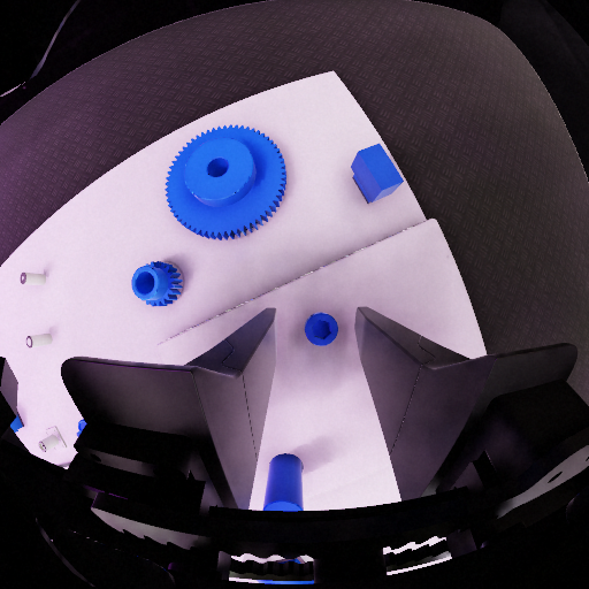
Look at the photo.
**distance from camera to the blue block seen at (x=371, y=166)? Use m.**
0.112

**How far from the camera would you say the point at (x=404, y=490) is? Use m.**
0.064

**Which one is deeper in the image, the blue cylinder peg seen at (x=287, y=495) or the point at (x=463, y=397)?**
blue cylinder peg seen at (x=287, y=495)

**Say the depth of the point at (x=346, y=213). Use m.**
0.138

